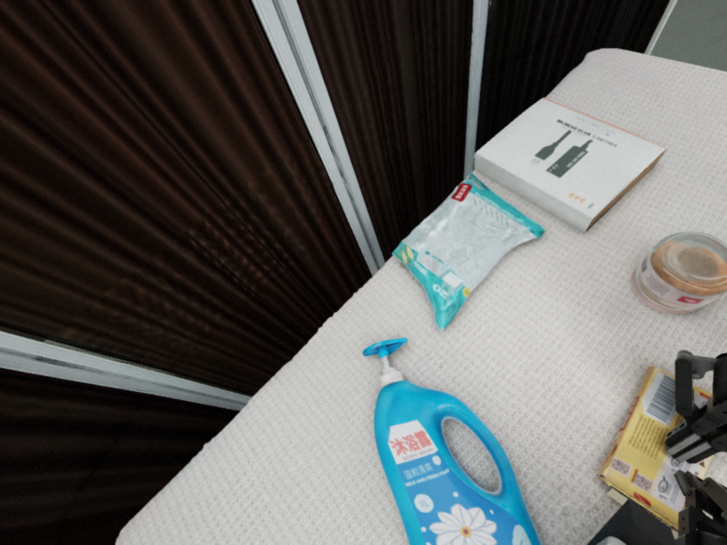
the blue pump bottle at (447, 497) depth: 338 mm
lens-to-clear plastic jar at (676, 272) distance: 386 mm
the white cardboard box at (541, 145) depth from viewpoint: 548 mm
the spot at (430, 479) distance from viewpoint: 349 mm
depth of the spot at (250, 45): 401 mm
